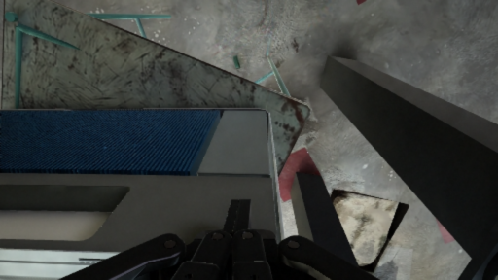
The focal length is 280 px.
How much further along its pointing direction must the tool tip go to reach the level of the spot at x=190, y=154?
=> 112 mm
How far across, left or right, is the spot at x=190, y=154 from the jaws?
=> left by 59 mm
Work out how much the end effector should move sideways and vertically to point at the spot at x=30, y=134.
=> left by 261 mm, then up by 14 mm
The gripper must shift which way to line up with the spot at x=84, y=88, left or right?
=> left
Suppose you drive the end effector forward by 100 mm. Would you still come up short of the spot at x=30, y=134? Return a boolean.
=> true
